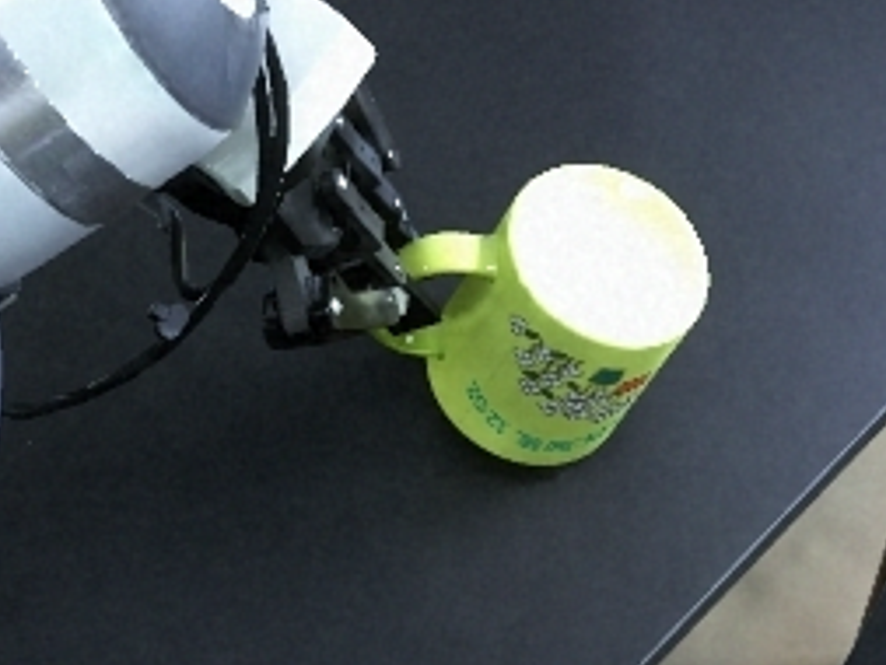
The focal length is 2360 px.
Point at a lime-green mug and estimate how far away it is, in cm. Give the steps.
Location: (520, 309)
Opposite edges: (441, 405), (658, 189)
Size in pixels = √((658 − 441)² + (405 − 189)²) = 306 px
Real size ≈ 12.4 cm
Depth = focal length × real size ÷ size in pixels = 2360 × 12.4 ÷ 306 = 95.6 cm
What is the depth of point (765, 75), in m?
1.098
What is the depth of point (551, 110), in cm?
107.5
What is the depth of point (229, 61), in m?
0.636
